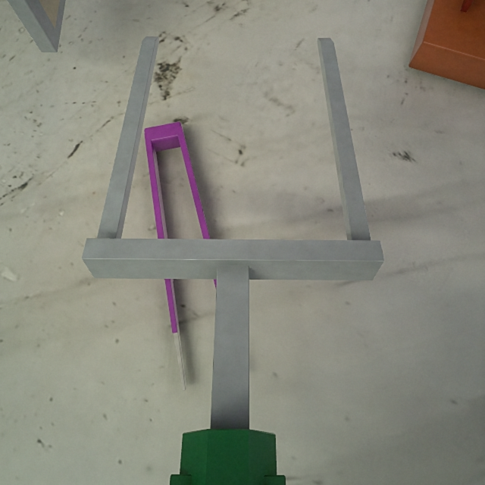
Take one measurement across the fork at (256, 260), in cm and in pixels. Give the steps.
Actual span ~ 8.4 cm
Opposite edges: (82, 259), (383, 262)
Span in the image = sqrt((383 - 82)**2 + (262 - 259)**2) = 301 px
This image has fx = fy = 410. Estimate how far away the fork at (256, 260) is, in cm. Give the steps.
Depth = focal length * actual span / span in the image = 410 * 8.4 / 301 = 11.4 cm
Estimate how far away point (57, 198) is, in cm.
23.8
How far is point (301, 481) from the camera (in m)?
0.20
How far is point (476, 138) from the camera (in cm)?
25.0
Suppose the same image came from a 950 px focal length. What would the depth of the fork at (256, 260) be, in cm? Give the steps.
Depth = focal length * actual span / span in the image = 950 * 8.4 / 301 = 26.5 cm
